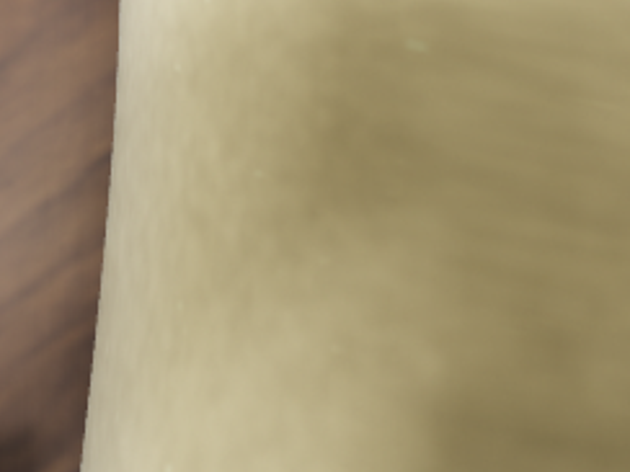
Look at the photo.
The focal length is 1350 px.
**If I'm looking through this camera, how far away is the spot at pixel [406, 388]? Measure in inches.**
About 4.2 in.

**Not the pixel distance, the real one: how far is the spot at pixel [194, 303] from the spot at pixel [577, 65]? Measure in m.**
I'd say 0.037 m.

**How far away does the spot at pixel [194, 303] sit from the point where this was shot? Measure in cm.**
Close to 11.1 cm.

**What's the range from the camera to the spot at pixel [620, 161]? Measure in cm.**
11.0 cm, roughly.

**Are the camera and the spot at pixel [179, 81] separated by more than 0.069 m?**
Yep

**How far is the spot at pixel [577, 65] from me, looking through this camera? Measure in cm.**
About 11.2 cm.

